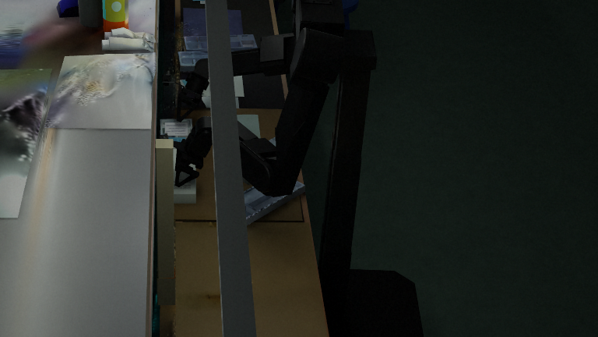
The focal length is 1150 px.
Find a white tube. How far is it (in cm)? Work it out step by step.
Pixel: (119, 46)
Endpoints: (102, 43), (151, 44)
Apparent size = sqrt((151 - 102)^2 + (44 - 43)^2) = 49 px
Actual size ≈ 13.4 cm
Depth = focal length * actual size / apparent size = 1150 * 13.4 / 49 = 314.5 cm
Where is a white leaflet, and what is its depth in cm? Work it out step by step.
Pixel: (180, 131)
Endpoints: (165, 129), (187, 129)
Apparent size = 187 - 165 = 22 px
Actual size ≈ 6.9 cm
Depth = focal length * actual size / apparent size = 1150 * 6.9 / 22 = 360.7 cm
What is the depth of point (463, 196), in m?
4.698
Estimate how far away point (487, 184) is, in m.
4.782
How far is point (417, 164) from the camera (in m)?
4.872
